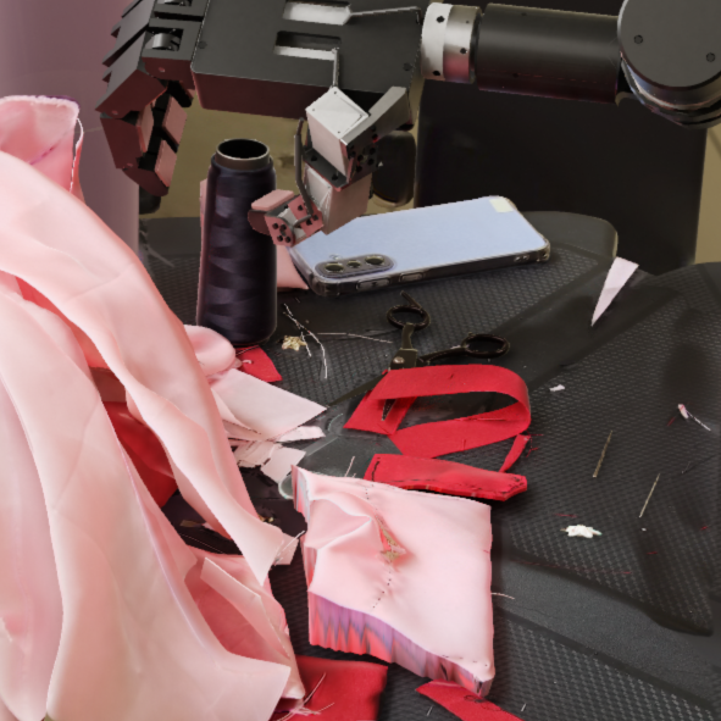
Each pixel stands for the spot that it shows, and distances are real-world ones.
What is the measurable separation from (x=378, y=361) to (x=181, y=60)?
0.26 m

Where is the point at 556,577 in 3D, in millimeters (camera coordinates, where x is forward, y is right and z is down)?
(1656, 110, 122)

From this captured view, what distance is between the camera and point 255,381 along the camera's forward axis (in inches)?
72.22

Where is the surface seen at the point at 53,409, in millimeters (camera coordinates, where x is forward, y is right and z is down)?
(1518, -158, 25)

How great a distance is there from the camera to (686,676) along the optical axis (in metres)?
1.58

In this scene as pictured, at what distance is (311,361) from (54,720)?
53.8 centimetres

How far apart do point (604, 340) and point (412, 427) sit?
176 mm

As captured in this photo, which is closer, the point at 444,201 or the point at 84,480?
the point at 84,480

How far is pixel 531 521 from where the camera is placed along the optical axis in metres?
1.71

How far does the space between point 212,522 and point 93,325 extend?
0.12 m

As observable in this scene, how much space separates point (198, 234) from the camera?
201.8 cm

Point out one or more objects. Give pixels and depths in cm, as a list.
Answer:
- smartphone (425, 236): 200.3 cm
- black scissors (405, 360): 185.4 cm
- folded red fabric offcut (462, 437): 178.7 cm
- pink stitched fabric (344, 550): 160.0 cm

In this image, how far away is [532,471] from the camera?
1.76 metres

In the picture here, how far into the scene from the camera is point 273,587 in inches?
64.42

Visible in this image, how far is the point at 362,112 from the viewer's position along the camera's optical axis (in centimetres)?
168.6

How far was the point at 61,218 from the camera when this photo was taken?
171.1 centimetres

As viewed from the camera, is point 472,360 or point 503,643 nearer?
point 503,643

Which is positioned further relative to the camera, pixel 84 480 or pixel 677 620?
pixel 677 620
